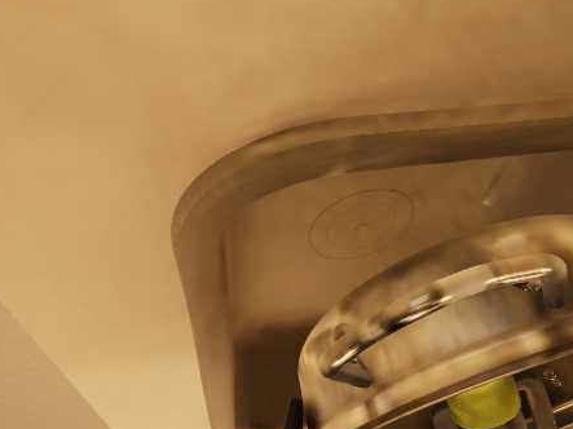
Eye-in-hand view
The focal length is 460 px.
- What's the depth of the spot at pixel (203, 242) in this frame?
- 4.6 inches
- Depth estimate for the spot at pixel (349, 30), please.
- 3.5 inches
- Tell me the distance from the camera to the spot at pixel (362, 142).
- 4.0 inches
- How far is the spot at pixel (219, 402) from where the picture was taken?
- 8.2 inches
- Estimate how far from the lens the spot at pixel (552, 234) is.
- 3.4 inches
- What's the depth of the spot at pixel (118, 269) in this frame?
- 5.0 inches
